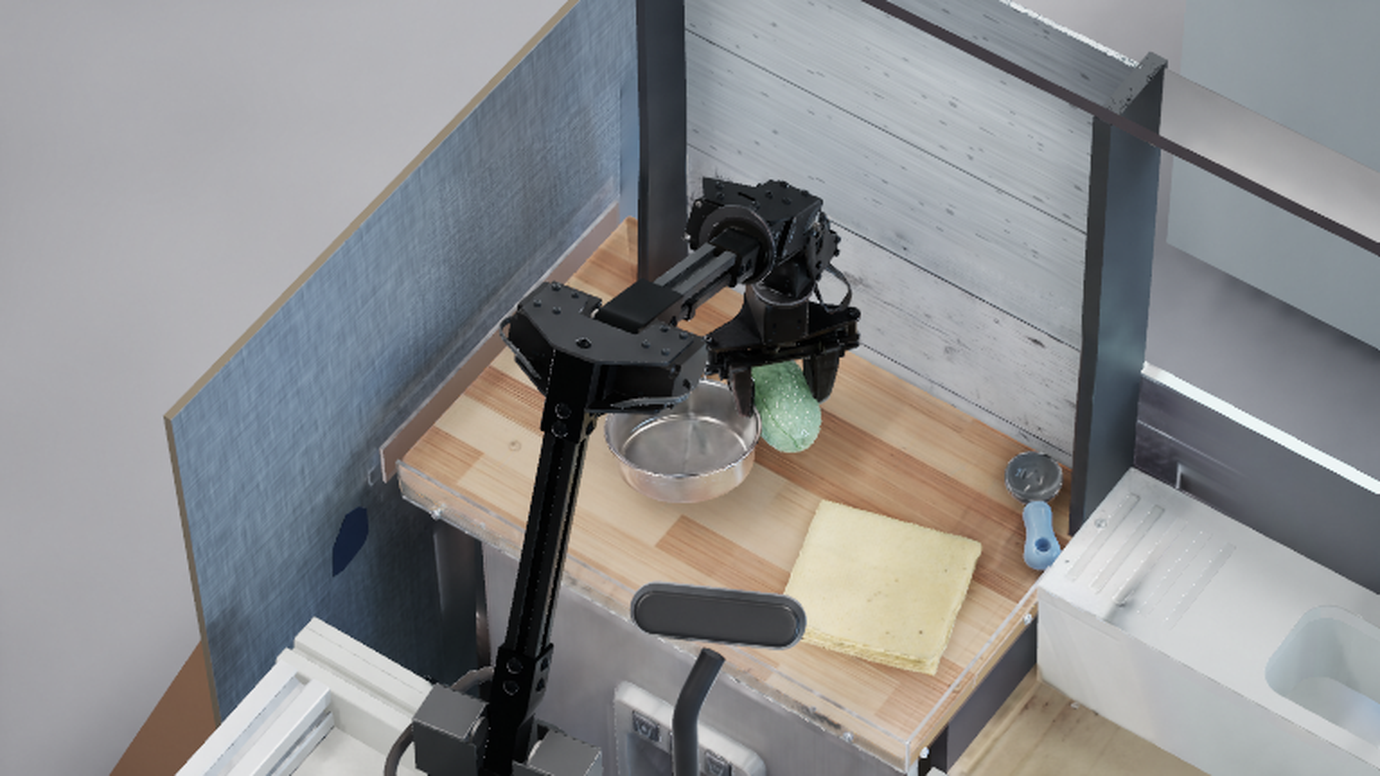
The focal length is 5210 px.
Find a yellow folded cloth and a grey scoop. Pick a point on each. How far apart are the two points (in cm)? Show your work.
Yellow folded cloth: pixel (899, 573), depth ≈ 320.9 cm
Grey scoop: pixel (1032, 475), depth ≈ 325.5 cm
Difference in the image plane ≈ 10.4 cm
Depth difference = 325.5 − 320.9 = 4.6 cm
Distance = √(difference in the image plane² + depth difference²) = √(10.4² + 4.6²) = 11.4 cm
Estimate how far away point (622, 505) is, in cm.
325.3
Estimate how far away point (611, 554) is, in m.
3.23
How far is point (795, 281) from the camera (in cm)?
313.7
